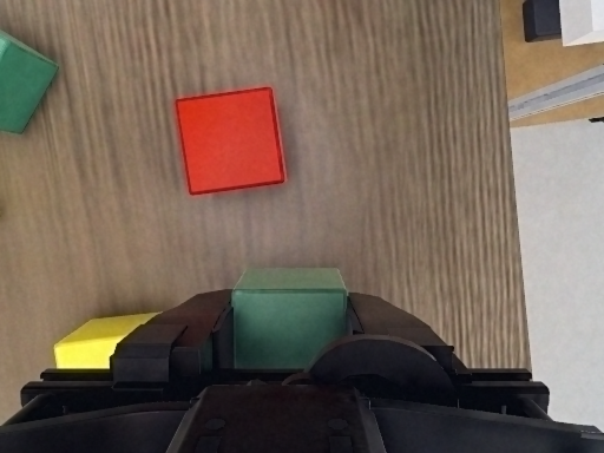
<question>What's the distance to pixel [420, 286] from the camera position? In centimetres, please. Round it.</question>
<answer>Roughly 17 cm from the viewpoint.</answer>
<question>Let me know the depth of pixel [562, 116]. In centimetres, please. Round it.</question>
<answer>Pixel [562, 116] sits about 71 cm away.</answer>
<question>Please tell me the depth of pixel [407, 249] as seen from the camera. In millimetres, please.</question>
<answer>172 mm, roughly.</answer>
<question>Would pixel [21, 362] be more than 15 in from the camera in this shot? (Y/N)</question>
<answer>N</answer>
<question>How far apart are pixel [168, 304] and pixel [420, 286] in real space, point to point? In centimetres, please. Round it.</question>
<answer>Roughly 9 cm.</answer>
